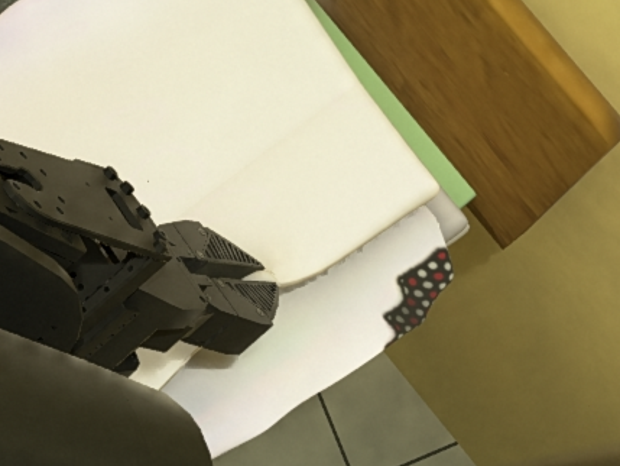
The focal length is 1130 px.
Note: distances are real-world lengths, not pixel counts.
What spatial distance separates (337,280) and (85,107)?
17.8 cm

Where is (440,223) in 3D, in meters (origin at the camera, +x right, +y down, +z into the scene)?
(0.080, -0.006, 0.692)

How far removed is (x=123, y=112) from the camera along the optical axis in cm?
67.2

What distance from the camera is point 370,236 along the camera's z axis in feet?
2.105

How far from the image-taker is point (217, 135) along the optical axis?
0.669m

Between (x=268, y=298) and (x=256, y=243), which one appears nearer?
(x=268, y=298)

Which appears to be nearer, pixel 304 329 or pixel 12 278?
pixel 12 278

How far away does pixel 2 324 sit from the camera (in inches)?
13.82

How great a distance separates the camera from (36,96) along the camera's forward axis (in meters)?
0.674

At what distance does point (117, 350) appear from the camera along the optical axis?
456 millimetres

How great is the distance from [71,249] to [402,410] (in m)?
1.148

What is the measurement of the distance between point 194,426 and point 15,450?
8.3 centimetres

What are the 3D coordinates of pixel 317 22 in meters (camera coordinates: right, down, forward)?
(0.004, -0.125, 0.678)

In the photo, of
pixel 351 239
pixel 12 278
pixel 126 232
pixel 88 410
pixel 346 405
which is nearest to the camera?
pixel 88 410

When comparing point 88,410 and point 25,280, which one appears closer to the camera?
point 88,410

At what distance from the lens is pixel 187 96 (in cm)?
67.2

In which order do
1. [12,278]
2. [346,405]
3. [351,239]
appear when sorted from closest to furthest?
[12,278], [351,239], [346,405]

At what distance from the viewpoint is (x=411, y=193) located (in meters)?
0.640

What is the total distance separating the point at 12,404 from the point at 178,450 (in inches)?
2.65

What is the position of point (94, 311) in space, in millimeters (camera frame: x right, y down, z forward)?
(-79, 29, 421)

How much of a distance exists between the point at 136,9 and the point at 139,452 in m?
0.421

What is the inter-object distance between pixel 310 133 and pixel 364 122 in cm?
3.3

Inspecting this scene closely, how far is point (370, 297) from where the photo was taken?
0.673m
